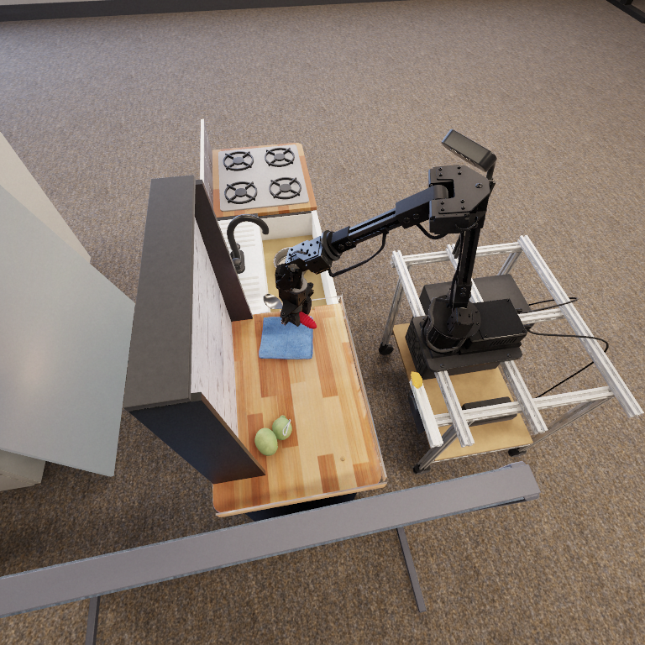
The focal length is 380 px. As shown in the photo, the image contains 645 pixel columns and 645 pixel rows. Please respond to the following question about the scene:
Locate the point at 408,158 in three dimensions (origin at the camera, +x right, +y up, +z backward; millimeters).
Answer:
(468, 892, -2065)

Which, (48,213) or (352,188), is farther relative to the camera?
(352,188)

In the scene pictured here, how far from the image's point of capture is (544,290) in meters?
1.569

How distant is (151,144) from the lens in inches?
83.15

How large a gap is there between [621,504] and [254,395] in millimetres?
1159

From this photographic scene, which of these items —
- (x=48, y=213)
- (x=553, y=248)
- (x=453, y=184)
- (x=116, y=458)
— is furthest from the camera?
(x=553, y=248)

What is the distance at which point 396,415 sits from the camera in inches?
49.95

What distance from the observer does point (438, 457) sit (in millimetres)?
1028

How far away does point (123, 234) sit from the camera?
5.654 feet

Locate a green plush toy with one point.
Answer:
(282, 431)

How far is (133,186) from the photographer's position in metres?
1.914

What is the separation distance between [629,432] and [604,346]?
0.327 meters

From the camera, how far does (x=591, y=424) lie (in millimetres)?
1257

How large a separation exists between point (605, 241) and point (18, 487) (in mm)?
2404

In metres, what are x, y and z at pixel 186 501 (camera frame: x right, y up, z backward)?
(-0.399, -0.527, -1.118)

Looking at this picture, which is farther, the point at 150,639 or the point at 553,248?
the point at 553,248

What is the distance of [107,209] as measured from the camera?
5.957 feet

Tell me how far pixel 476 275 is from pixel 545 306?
0.950ft
